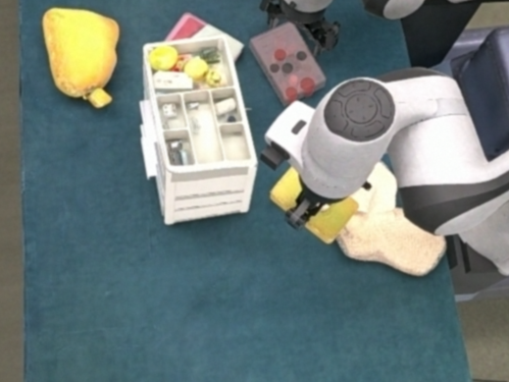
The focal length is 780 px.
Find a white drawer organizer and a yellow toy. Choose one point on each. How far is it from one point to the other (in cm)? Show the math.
White drawer organizer: pixel (231, 153), depth: about 111.5 cm
Yellow toy: pixel (159, 58), depth: about 111.8 cm
Difference across the image: about 17.2 cm
Depth difference = 111.8 - 111.5 = 0.3 cm
Straight-line distance = sqrt(difference across the image^2 + depth difference^2) = sqrt(17.2^2 + 0.3^2) = 17.2 cm
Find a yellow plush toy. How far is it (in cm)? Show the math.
Pixel: (72, 32)
Edges: (75, 97), (82, 9)
Size in pixels = sqrt((82 - 75)^2 + (97 - 9)^2) = 88 px
Real size: about 15.5 cm
Depth = focal length * real size / size in pixels = 780 * 15.5 / 88 = 137.4 cm
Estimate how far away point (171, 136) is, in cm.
111.2
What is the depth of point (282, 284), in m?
1.263
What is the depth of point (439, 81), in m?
0.838
